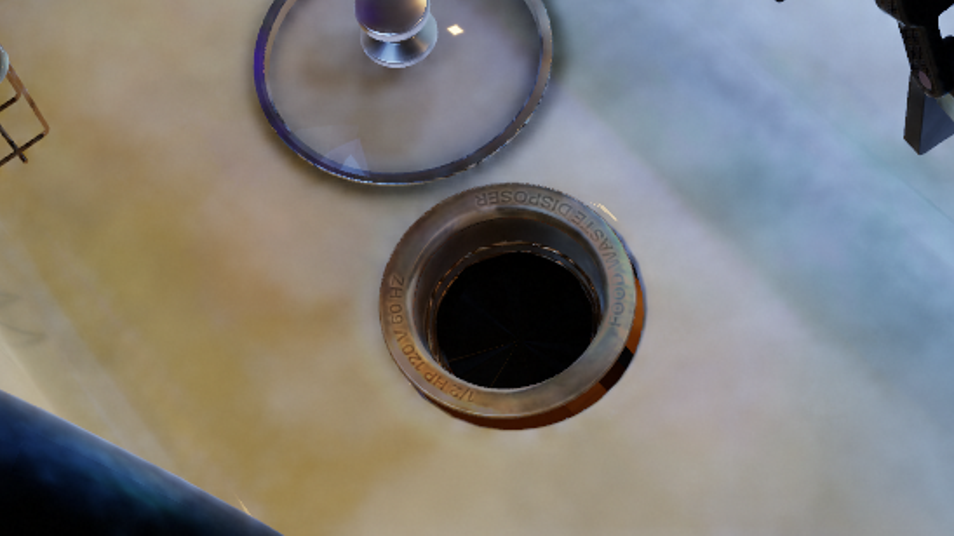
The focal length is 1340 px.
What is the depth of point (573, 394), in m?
0.574
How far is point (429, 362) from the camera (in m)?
0.584
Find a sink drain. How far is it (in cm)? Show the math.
Pixel: (537, 314)
Endpoints: (379, 301), (637, 301)
Apparent size = 637 - 379 = 258 px
Actual size: about 11.5 cm
Depth = focal length * actual size / apparent size = 1340 * 11.5 / 258 = 59.7 cm
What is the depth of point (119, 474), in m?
0.069
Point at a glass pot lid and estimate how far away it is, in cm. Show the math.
Pixel: (429, 47)
Endpoints: (254, 57), (553, 57)
Apparent size = 553 - 254 = 299 px
Actual size: about 14.6 cm
Depth = focal length * actual size / apparent size = 1340 * 14.6 / 299 = 65.4 cm
